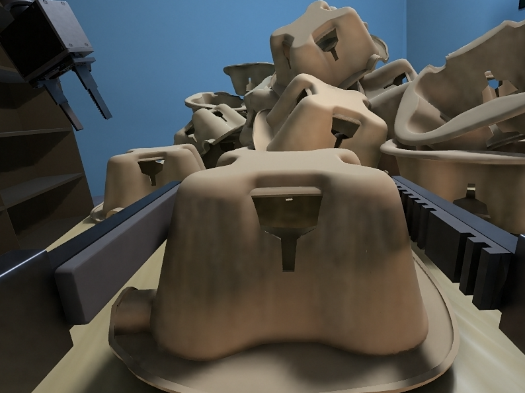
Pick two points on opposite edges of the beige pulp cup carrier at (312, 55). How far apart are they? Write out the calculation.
Real span ≈ 11.1 cm
Edge pixels: (270, 84), (363, 23)
Span in the image = √((363 - 270)² + (84 - 23)²) = 111 px
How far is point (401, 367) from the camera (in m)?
0.07
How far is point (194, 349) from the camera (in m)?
0.07
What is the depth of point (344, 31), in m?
0.21
